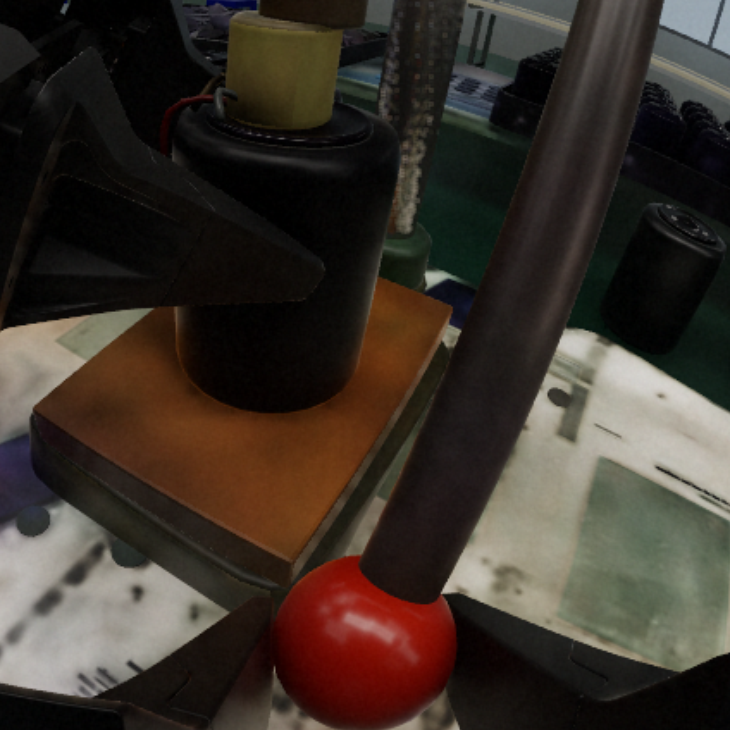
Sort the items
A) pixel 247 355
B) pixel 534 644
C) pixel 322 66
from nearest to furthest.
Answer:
pixel 534 644 → pixel 322 66 → pixel 247 355

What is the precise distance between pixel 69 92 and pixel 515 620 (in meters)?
0.11

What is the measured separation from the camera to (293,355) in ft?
0.53

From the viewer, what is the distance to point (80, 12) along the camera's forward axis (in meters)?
0.15

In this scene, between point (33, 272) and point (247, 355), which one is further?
point (247, 355)

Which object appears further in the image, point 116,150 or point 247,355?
point 247,355

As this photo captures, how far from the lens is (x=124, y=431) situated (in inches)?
6.35

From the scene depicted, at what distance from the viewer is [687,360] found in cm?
36.3

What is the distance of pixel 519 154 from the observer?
0.63 meters

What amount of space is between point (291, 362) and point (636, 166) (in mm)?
579

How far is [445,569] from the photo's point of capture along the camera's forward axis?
83 mm

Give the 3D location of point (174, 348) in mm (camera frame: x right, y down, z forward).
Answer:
(-67, -6, 193)

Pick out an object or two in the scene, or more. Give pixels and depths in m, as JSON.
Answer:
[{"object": "green press", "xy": [262, 47], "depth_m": 0.119}, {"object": "grey press lever", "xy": [379, 646], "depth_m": 0.076}, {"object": "orange block", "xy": [224, 494], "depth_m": 0.152}]

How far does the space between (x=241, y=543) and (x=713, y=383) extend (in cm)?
34.7

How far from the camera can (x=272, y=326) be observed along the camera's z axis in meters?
0.15

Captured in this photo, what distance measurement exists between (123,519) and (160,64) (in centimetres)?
15.0

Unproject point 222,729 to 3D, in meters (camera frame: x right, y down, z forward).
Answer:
(-0.015, 0.042, 0.054)

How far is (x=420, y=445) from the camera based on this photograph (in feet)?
0.28
